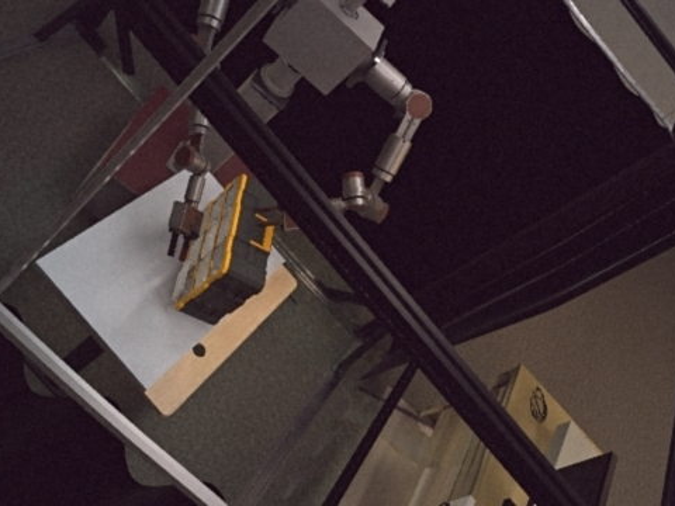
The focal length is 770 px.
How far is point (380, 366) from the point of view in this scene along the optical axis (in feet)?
12.106

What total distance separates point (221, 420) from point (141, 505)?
6.785 feet

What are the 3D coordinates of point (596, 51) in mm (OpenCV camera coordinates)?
(1004, -781, 2936)

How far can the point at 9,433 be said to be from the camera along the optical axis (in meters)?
1.034

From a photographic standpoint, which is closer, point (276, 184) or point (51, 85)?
point (276, 184)

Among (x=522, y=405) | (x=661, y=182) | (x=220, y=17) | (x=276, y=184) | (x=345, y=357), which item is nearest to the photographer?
(x=276, y=184)

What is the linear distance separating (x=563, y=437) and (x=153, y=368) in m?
1.773

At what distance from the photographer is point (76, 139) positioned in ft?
10.752

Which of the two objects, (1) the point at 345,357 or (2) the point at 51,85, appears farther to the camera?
(1) the point at 345,357

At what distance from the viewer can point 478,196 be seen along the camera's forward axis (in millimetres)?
3460

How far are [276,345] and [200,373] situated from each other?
39.58 inches

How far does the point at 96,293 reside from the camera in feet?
7.684

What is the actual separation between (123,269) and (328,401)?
1.392 metres

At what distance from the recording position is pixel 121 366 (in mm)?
2308

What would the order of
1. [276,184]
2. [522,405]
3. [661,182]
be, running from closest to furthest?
[276,184] < [661,182] < [522,405]

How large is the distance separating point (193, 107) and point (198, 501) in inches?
67.06

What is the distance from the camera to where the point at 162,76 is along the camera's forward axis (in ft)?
12.377

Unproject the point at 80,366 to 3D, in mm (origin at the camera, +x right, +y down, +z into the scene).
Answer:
(-841, 371, 2557)

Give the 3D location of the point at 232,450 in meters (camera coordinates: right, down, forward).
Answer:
(-0.416, 0.786, 3.077)

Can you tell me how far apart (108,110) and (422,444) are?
2155 millimetres

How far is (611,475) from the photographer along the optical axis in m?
2.680

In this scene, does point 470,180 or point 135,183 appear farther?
point 470,180

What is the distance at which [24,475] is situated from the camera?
1.184 m
